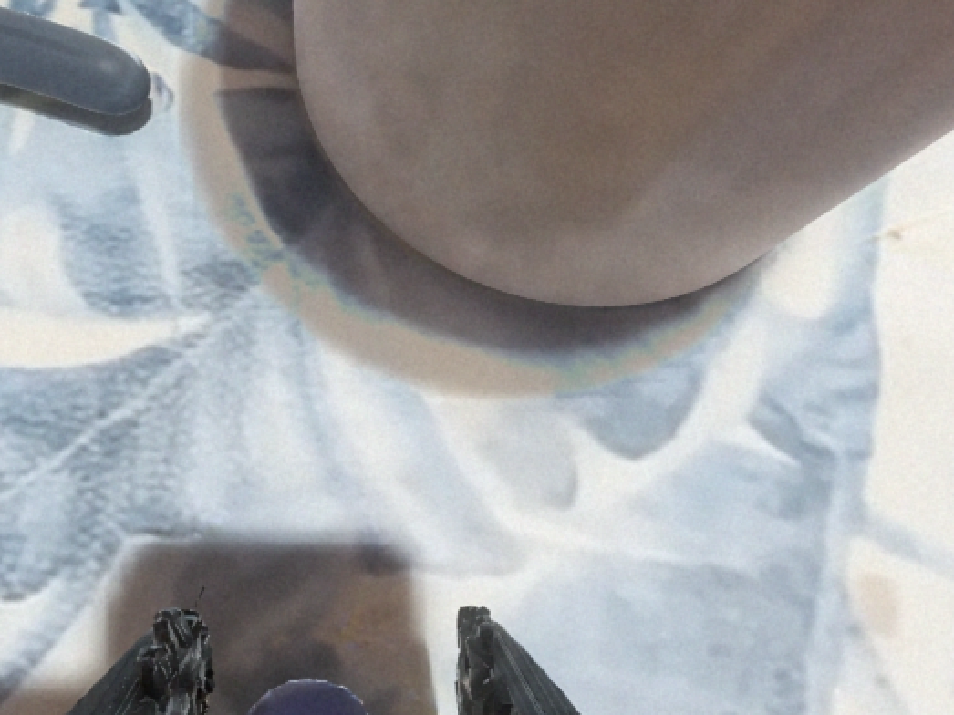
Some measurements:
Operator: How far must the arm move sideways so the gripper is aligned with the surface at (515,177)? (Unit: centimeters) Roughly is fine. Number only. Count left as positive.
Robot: -2
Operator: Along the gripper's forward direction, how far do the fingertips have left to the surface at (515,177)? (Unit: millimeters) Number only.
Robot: 27
